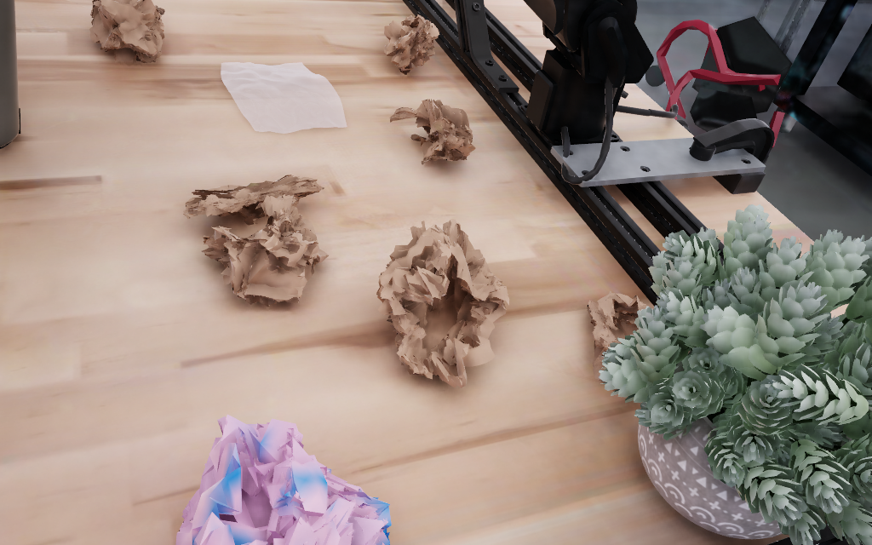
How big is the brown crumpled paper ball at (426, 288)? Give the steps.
Real size ≈ 8.1 cm
Opposite edges: (395, 245), (481, 364)
Size in pixels = √((481 − 395)² + (364 − 245)²) = 147 px
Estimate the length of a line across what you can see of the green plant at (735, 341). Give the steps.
Real size ≈ 14.9 cm
Opposite edges: (735, 216), (735, 537)
Size in pixels = 537 − 216 = 321 px
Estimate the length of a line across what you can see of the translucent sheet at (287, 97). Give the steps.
Real size ≈ 8.6 cm
Opposite edges: (232, 97), (339, 97)
Size in pixels = 339 − 232 = 107 px
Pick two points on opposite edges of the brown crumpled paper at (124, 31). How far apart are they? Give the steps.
Real size ≈ 5.9 cm
Opposite edges: (90, 31), (163, 31)
Size in pixels = 163 − 90 = 73 px
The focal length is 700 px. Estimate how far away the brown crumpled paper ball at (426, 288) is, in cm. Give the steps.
Distance = focal length × real size / size in pixels = 700 × 8.1 / 147 = 38.6 cm
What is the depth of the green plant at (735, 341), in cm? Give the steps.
Distance = focal length × real size / size in pixels = 700 × 14.9 / 321 = 32.5 cm
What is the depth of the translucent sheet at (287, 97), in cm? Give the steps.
Distance = focal length × real size / size in pixels = 700 × 8.6 / 107 = 56.3 cm
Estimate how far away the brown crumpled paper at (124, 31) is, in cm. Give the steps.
Distance = focal length × real size / size in pixels = 700 × 5.9 / 73 = 56.6 cm
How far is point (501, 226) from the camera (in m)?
0.507
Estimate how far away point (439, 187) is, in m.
0.531
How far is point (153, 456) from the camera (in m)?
0.324
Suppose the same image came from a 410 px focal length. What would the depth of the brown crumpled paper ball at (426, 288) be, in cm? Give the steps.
Distance = focal length × real size / size in pixels = 410 × 8.1 / 147 = 22.6 cm
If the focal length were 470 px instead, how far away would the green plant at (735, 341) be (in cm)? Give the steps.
Distance = focal length × real size / size in pixels = 470 × 14.9 / 321 = 21.8 cm
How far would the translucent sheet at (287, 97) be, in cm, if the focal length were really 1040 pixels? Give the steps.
Distance = focal length × real size / size in pixels = 1040 × 8.6 / 107 = 83.6 cm
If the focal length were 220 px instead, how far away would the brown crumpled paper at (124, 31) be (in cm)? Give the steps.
Distance = focal length × real size / size in pixels = 220 × 5.9 / 73 = 17.8 cm
